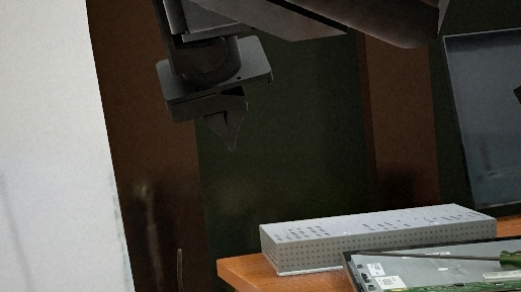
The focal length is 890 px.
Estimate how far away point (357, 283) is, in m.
0.867
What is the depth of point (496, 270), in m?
0.830
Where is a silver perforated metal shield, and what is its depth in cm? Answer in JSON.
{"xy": [365, 232], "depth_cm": 97.5}
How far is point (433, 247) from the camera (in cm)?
96.8
